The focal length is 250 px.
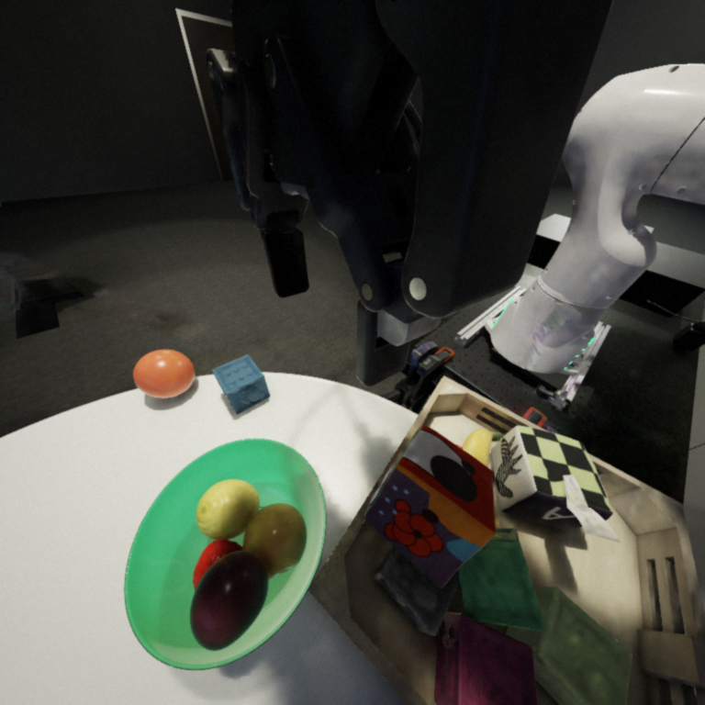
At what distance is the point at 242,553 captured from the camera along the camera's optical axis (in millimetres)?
200

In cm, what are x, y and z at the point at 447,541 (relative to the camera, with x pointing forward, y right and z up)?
(18.4, 7.1, -14.1)

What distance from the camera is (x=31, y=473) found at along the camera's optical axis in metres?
0.296

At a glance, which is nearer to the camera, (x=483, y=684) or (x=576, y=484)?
(x=483, y=684)

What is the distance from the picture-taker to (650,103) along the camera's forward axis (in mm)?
266

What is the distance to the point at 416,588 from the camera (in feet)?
0.678

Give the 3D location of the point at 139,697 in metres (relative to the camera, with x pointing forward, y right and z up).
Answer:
(0.194, -0.167, -0.271)

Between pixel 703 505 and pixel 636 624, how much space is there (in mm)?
1372

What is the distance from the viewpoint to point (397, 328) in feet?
0.229

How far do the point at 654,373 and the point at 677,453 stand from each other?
22.2cm

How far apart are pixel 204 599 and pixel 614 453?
0.593 metres

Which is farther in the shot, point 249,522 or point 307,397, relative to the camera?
point 307,397

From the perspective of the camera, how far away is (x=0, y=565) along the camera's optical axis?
0.239 metres

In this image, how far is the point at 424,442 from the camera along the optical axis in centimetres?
22.2

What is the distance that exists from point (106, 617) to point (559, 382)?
67.2 cm

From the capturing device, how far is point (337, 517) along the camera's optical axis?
0.938 feet

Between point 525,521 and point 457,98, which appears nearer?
point 457,98
